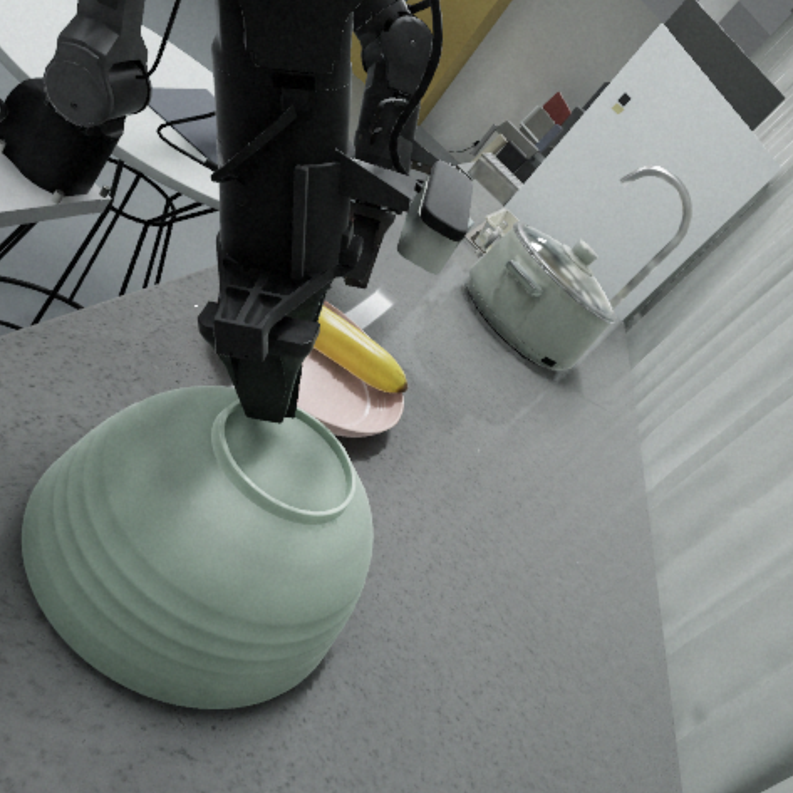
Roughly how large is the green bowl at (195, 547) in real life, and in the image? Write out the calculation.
Real size ~ 16.9 cm
Edge pixels: (92, 431), (321, 660)
Size in the image = sqrt((321 - 92)**2 + (660 - 431)**2) = 324 px
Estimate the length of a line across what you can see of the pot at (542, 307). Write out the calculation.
Real size ~ 25.4 cm
Edge pixels: (477, 249), (583, 355)
Size in the image = sqrt((583 - 477)**2 + (355 - 249)**2) = 150 px
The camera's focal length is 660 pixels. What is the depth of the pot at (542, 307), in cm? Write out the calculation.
Depth = focal length * real size / size in the image = 660 * 25.4 / 150 = 111.8 cm
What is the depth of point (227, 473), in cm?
32.2
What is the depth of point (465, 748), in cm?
43.0
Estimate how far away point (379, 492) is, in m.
0.556
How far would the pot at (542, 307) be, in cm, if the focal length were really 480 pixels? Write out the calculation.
Depth = focal length * real size / size in the image = 480 * 25.4 / 150 = 81.3 cm
